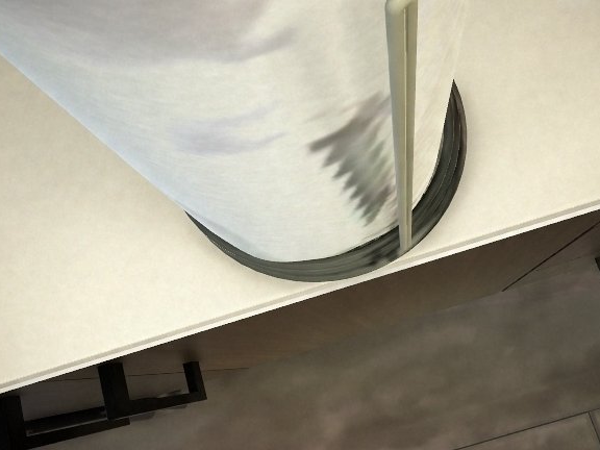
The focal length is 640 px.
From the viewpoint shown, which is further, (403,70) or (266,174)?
(266,174)

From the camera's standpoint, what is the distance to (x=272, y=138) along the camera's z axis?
16.6 cm

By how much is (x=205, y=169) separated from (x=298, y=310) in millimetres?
338

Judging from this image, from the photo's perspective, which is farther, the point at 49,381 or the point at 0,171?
the point at 49,381

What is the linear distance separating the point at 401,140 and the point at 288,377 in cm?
110.3

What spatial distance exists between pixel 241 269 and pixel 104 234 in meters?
0.087

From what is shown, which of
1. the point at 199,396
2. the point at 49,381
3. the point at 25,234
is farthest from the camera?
the point at 199,396

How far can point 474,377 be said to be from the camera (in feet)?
3.789

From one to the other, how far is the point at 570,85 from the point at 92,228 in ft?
0.962

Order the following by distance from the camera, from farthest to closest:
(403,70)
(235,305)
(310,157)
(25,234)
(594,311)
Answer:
(594,311) > (25,234) > (235,305) > (310,157) > (403,70)

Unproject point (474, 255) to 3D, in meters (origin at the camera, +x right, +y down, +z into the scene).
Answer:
(0.135, 0.024, 0.491)

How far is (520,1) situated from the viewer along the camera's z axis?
0.376 metres

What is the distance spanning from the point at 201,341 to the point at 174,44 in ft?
1.408

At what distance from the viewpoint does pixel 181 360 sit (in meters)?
0.640

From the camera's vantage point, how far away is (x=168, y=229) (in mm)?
383

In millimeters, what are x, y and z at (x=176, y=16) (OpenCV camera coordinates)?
(-21, -36, 111)

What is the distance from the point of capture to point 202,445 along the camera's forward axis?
121.1cm

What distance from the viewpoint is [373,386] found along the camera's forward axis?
1.181 metres

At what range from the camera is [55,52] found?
0.418 ft

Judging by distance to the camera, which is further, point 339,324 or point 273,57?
point 339,324

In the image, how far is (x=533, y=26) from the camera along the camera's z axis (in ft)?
1.219

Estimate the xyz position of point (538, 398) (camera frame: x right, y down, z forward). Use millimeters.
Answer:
(425, 310, 1130)

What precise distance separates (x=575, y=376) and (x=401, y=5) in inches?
46.28
